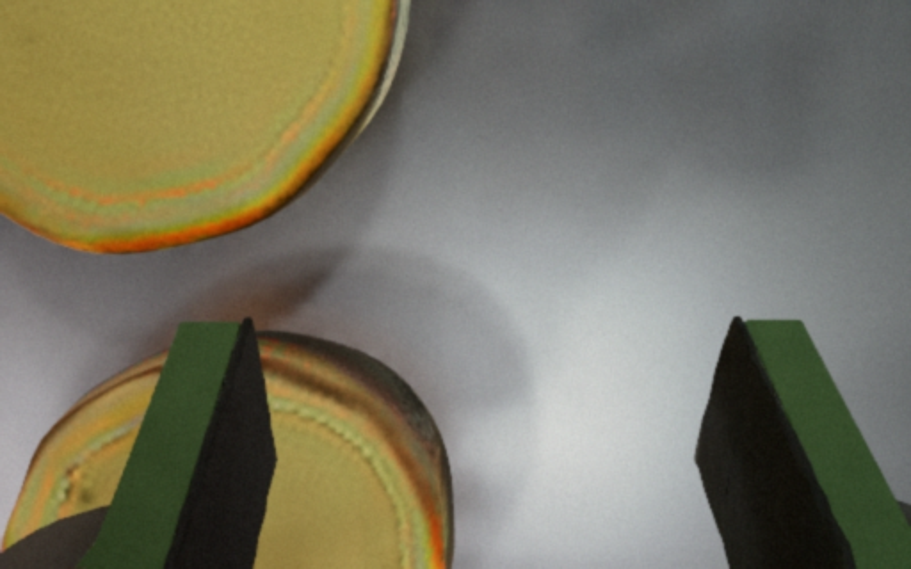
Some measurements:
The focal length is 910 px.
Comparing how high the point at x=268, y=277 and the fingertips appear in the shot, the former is higher.
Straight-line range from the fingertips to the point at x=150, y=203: 3.2 inches.
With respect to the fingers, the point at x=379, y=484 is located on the left.
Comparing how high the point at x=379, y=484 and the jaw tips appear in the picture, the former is lower.
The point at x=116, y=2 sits 3.8 inches from the gripper's fingertips.
